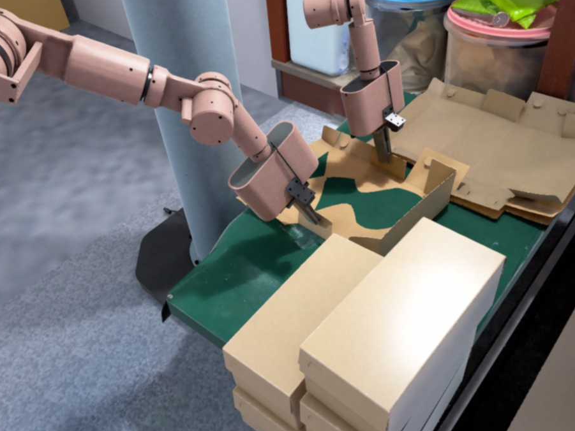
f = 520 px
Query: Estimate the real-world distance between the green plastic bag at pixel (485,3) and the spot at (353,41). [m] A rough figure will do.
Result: Roughly 0.54m in a straight line.
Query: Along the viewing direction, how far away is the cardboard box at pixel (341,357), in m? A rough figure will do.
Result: About 0.52m from the camera.
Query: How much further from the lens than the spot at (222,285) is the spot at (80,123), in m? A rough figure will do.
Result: It's 0.95m farther away.
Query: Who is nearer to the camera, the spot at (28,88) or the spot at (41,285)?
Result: Pretty sure it's the spot at (41,285).
